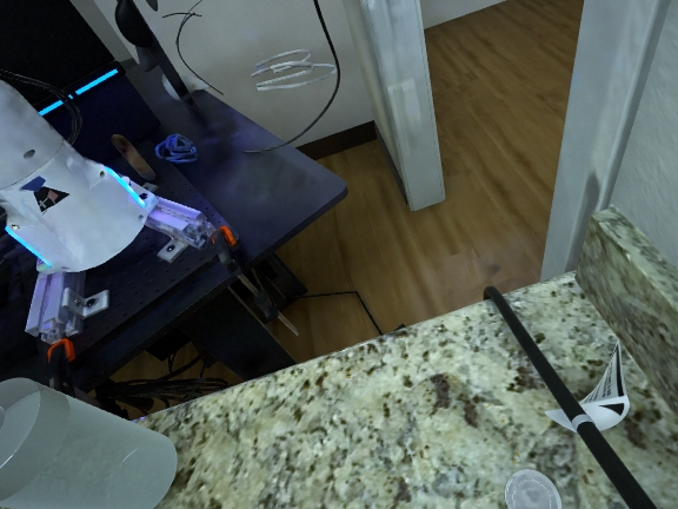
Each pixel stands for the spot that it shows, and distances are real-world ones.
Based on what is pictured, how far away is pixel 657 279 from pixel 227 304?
616 mm

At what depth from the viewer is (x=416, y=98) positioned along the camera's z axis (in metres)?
1.212

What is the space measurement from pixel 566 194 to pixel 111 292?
618 mm

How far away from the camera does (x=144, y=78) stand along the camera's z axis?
120.3cm

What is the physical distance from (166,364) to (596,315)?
1448 millimetres

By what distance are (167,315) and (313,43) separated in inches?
53.25

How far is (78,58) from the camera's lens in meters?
0.841

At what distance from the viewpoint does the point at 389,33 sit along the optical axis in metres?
1.066

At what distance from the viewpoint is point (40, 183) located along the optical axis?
1.723ft

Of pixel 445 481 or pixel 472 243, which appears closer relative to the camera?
pixel 445 481

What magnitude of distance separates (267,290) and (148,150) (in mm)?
421

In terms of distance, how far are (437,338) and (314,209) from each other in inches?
14.47

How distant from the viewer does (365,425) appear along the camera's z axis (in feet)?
0.946

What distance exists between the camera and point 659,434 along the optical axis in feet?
0.745

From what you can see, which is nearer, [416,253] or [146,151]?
[146,151]

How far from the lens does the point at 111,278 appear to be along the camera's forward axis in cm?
65.1

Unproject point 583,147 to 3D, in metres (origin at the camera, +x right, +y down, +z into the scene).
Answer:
(0.163, -0.071, 0.252)

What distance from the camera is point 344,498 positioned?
264 millimetres

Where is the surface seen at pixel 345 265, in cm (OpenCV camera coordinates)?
(3.0, 4.2, 148.9)

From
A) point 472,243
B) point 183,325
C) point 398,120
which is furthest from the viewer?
point 472,243

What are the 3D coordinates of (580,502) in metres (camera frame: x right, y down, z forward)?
(0.141, 0.144, 0.221)

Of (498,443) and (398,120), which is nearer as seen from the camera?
(498,443)

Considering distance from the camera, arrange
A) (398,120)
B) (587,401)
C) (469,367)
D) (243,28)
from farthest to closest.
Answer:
(243,28) → (398,120) → (469,367) → (587,401)
